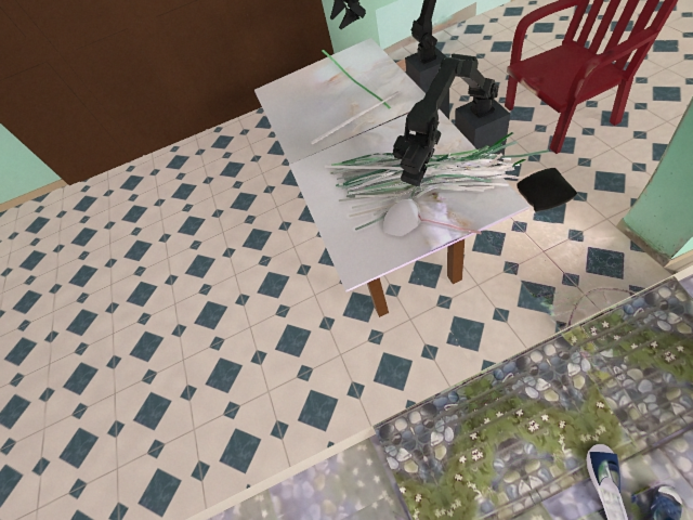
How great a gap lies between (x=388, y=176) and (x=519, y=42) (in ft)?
3.718

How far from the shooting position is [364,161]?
1.420 m

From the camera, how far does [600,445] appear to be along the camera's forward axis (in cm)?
130.5

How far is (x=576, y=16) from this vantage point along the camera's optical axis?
6.188ft

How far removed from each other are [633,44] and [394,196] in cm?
118.0

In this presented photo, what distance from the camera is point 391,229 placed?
1.242 m

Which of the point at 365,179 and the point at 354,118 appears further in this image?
the point at 354,118

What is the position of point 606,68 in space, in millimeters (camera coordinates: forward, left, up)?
(1804, -1170, 858)

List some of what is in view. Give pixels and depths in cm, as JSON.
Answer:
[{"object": "red armchair", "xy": [557, 69], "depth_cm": 186.7}, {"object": "rounded whitish blob", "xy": [394, 223], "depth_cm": 124.1}, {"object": "blue slipper", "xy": [666, 497], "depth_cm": 119.8}]

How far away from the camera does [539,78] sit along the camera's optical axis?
185.7 centimetres

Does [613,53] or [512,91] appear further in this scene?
[512,91]

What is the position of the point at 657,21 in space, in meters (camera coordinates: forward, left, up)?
(1.571, -1.218, 0.934)

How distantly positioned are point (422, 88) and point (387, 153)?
537 mm

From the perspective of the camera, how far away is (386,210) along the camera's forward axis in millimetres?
1300

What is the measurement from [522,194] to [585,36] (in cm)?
83.5

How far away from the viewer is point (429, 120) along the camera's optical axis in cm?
101.5

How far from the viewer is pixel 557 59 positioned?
6.274 feet

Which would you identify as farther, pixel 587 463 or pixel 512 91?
pixel 512 91
